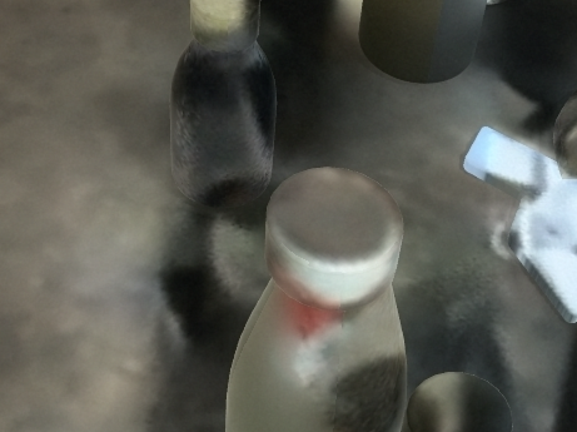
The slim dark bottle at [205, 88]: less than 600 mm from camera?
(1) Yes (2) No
(1)
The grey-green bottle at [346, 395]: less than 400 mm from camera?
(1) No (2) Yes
(2)
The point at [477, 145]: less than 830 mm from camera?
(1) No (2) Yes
(2)
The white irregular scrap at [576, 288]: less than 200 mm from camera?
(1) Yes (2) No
(2)
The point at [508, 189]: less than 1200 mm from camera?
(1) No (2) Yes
(2)
